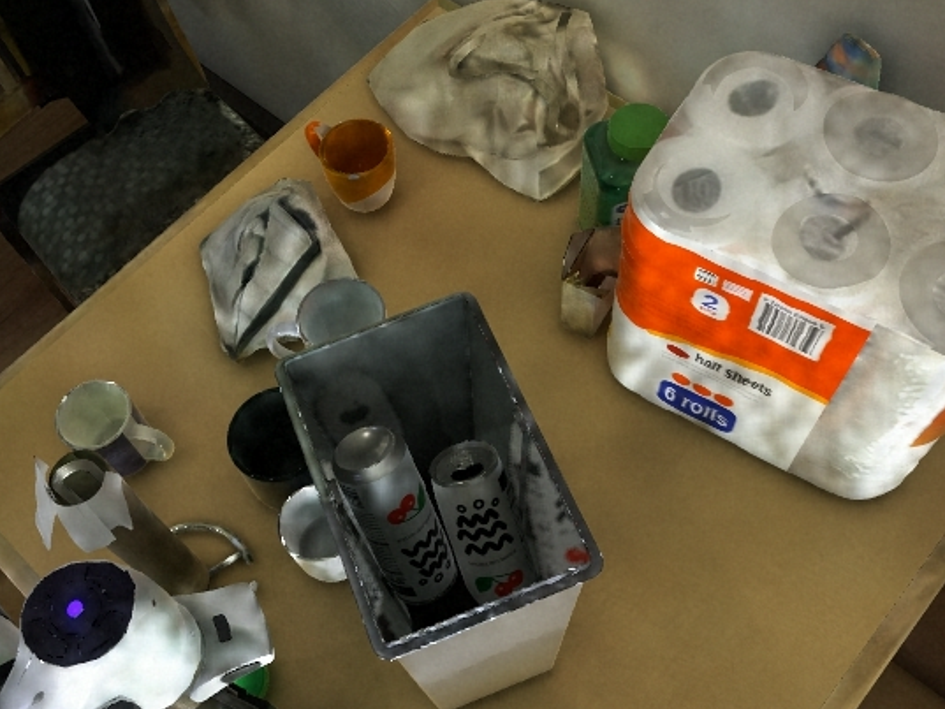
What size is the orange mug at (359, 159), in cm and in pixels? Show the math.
True size ≈ 10.6 cm
Opposite edges: (341, 122), (383, 205)
Size in pixels = sqrt((383 - 341)^2 + (205 - 122)^2) = 93 px
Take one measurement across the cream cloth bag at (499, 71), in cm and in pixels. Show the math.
True size ≈ 21.3 cm
Opposite edges: (457, 156), (536, 0)
Size in pixels = sqrt((536 - 457)^2 + (156 - 0)^2) = 175 px
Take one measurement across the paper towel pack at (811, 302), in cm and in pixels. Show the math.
True size ≈ 35.0 cm
Opposite edges: (747, 450), (902, 97)
Size in pixels = sqrt((902 - 747)^2 + (450 - 97)^2) = 386 px
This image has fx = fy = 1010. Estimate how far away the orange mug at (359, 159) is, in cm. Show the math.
Depth = focal length * true size / size in pixels = 1010 * 10.6 / 93 = 115.1 cm
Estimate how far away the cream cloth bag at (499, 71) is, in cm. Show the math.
Depth = focal length * true size / size in pixels = 1010 * 21.3 / 175 = 122.9 cm
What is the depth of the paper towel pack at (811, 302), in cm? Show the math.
Depth = focal length * true size / size in pixels = 1010 * 35.0 / 386 = 91.6 cm
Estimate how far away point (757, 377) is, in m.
0.896
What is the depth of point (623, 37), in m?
1.202
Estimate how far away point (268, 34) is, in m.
1.916
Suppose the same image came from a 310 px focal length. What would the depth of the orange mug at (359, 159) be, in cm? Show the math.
Depth = focal length * true size / size in pixels = 310 * 10.6 / 93 = 35.3 cm
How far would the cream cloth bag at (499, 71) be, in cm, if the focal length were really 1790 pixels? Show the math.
Depth = focal length * true size / size in pixels = 1790 * 21.3 / 175 = 217.9 cm
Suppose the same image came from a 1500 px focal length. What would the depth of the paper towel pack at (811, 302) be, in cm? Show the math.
Depth = focal length * true size / size in pixels = 1500 * 35.0 / 386 = 136.0 cm
